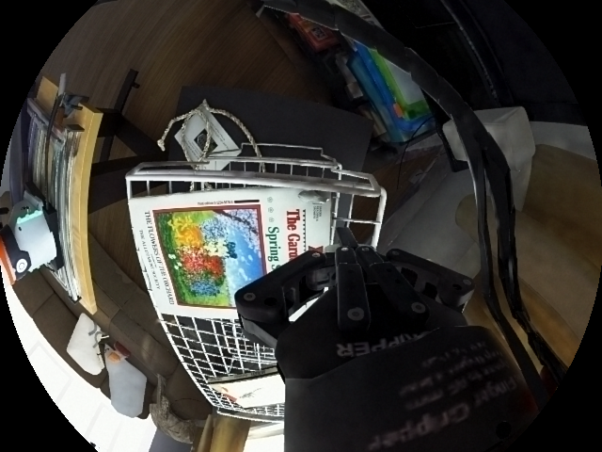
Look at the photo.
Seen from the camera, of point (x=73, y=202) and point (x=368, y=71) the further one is point (x=368, y=71).
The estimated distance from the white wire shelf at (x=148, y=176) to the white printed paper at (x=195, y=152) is 42.8 cm.
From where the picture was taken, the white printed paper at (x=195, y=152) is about 50.0 cm away.
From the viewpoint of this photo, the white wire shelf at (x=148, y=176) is 13.9 cm away.
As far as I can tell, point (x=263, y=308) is 7.7 cm from the camera.
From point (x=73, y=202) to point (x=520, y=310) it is 62.2 cm.
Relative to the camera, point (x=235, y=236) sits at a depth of 16.7 cm.
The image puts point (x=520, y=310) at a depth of 2.8 cm.
